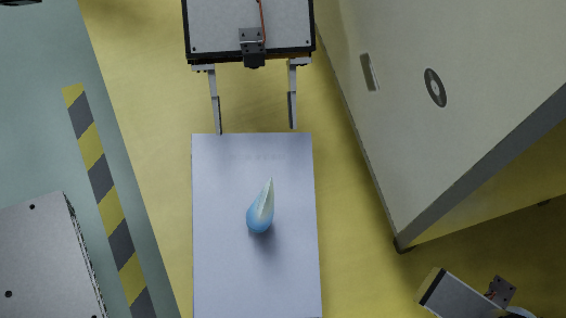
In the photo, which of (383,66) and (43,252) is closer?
(383,66)

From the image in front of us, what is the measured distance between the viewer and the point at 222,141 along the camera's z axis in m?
1.03

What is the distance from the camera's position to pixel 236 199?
1009 millimetres

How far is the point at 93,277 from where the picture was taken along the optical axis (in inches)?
60.03

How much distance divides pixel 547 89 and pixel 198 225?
552mm

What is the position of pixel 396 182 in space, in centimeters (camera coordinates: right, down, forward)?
(13.7, 2.9, 92.9)

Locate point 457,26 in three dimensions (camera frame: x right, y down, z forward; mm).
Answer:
(148, -113, 655)

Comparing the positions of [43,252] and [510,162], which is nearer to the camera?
[510,162]

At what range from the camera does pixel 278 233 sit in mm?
1000

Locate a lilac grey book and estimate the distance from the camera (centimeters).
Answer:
(238, 280), 97.7 centimeters

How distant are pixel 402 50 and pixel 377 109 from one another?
0.14 m

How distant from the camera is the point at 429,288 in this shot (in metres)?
0.78

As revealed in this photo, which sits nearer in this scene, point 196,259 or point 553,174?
point 553,174

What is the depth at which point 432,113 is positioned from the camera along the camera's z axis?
0.76 m

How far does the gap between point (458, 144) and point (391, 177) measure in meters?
0.22

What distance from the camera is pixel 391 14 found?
0.79 metres

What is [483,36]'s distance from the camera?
61.7cm

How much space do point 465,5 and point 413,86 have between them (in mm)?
166
